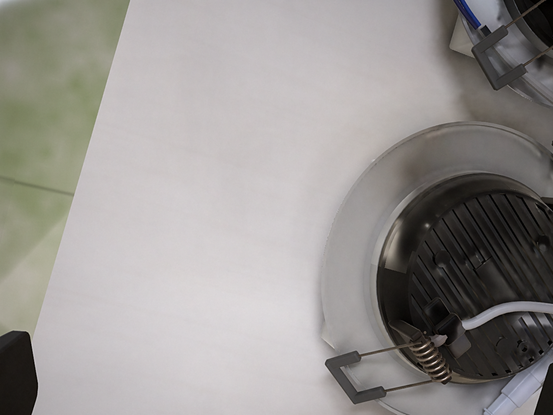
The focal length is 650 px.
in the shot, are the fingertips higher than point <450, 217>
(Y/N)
N.
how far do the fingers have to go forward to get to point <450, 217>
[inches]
About 4.5 in.
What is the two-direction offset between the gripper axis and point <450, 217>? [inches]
2.2 in right and 1.2 in down.
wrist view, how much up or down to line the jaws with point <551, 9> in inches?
1.3 in up.
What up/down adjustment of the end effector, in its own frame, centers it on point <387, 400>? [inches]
4.0 in down.
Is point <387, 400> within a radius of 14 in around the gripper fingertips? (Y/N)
Y.
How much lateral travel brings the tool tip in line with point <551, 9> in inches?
3.6 in right.
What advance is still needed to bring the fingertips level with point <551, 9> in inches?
About 6.1 in.
